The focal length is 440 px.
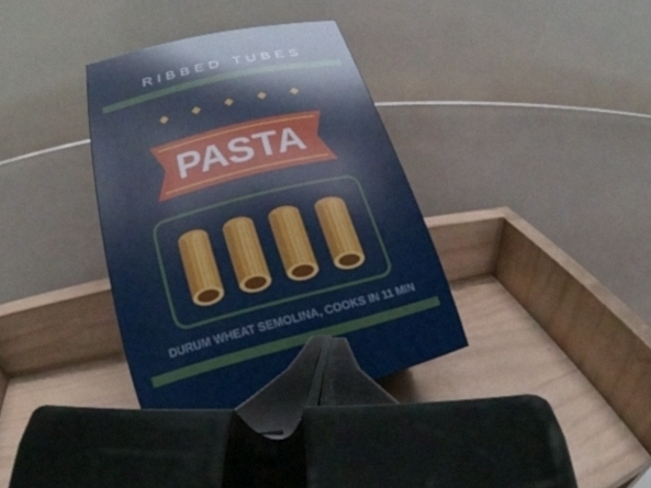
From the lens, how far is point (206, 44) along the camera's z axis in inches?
8.47

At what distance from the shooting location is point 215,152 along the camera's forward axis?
194mm

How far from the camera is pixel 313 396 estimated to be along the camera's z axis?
88 millimetres

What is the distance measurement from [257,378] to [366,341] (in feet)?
0.155

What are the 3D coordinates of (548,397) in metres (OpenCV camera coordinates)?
(0.129, 0.087, 0.220)

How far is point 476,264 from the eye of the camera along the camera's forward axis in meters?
0.315

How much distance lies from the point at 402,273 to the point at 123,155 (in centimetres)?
14.0

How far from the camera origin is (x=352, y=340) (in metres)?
0.177

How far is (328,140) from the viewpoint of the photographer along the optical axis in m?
0.205

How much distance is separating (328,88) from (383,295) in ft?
0.359

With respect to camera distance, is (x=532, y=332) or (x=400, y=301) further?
(x=532, y=332)

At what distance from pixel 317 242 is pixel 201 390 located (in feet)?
0.255

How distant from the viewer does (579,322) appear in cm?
23.4

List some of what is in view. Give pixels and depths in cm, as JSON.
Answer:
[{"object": "blue pasta box", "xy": [213, 257], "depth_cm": 17.9}]

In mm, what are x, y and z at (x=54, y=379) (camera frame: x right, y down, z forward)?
(-184, 85, 247)

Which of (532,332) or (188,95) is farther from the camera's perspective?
(532,332)

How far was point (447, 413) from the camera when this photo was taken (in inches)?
1.26

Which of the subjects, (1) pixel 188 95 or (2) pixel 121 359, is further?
(2) pixel 121 359
